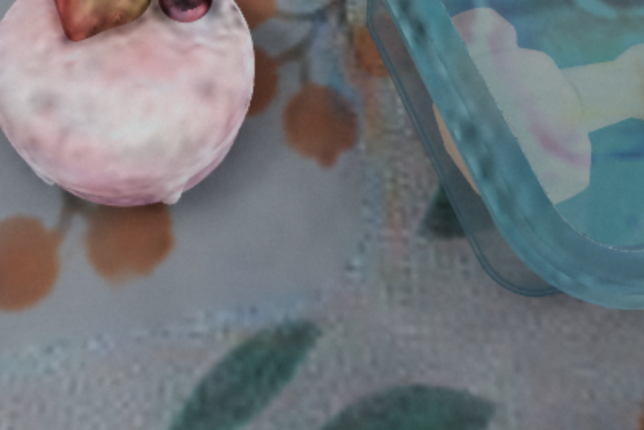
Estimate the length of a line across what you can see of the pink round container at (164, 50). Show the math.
Actual size ~ 6.6 cm
Edges: (13, 3), (230, 148)
Size in the image = sqrt((230 - 13)**2 + (148 - 3)**2) = 261 px
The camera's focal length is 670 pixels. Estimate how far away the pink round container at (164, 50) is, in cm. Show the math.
Depth = focal length * actual size / size in the image = 670 * 6.6 / 261 = 16.9 cm
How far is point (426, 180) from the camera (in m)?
0.177
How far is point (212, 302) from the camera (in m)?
0.164
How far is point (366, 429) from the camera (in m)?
0.151
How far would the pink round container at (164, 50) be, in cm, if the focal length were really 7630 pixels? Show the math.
Depth = focal length * actual size / size in the image = 7630 * 6.6 / 261 = 192.9 cm
